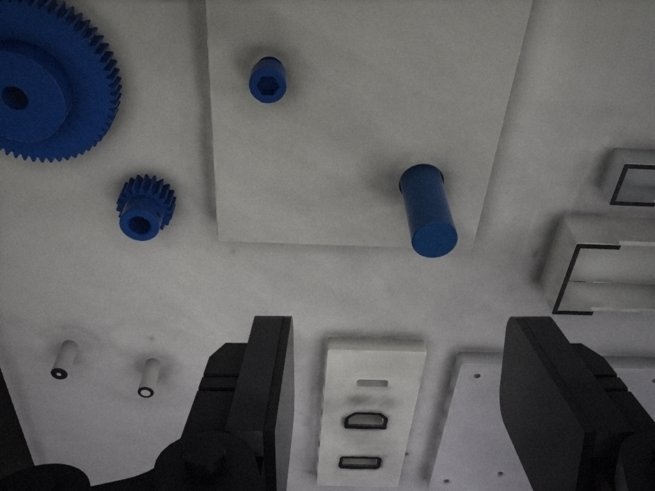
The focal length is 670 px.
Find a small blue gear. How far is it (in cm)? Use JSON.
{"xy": [151, 212], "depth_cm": 25.5}
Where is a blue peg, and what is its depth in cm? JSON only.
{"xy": [428, 241], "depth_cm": 22.7}
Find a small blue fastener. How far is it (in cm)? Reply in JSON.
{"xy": [263, 88], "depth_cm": 22.2}
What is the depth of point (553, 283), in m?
0.29
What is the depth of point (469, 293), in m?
0.31
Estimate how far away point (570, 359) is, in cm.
10.6
